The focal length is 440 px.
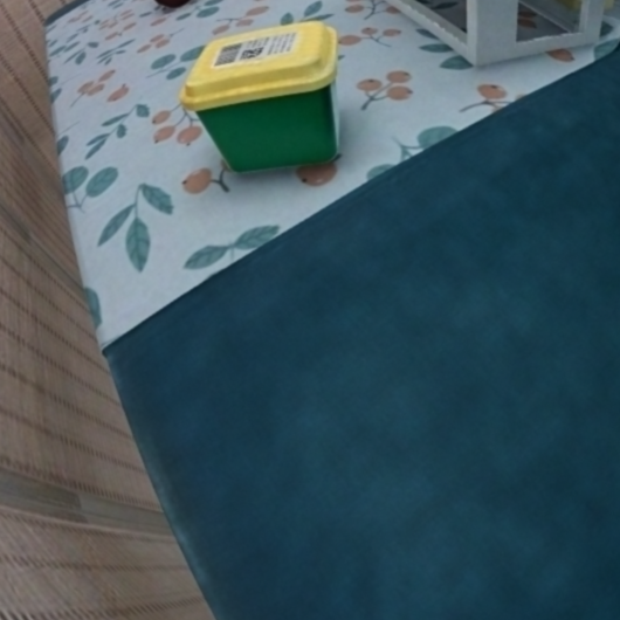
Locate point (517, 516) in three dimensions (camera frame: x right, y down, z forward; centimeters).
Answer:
(8.4, 8.4, 15.3)

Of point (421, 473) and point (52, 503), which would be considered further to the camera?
point (52, 503)

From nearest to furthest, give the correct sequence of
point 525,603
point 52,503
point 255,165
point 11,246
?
point 525,603, point 255,165, point 52,503, point 11,246

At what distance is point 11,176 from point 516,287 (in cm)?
98.6

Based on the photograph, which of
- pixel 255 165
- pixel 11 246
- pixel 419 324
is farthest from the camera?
pixel 11 246

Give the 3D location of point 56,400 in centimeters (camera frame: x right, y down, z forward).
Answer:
(-36.7, 13.6, 56.7)

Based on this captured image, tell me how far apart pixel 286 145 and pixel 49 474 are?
0.48 metres

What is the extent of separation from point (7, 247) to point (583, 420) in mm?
764

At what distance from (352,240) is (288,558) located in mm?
161

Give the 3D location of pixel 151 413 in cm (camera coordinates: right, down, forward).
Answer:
(-7.9, 5.3, 20.9)

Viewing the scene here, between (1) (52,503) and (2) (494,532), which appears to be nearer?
(2) (494,532)

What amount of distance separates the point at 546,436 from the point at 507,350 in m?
0.04

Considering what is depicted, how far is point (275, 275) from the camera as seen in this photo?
0.775ft

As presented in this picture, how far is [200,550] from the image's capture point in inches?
6.74

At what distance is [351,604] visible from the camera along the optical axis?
150 mm

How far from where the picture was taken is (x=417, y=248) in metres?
0.23

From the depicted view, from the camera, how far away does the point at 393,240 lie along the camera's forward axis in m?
0.23

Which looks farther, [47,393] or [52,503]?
[47,393]

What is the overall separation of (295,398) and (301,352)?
0.075ft

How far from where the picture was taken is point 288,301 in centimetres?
22.6

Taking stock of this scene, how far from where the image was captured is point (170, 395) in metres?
0.21

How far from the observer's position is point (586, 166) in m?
0.23

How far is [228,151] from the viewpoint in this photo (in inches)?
10.26
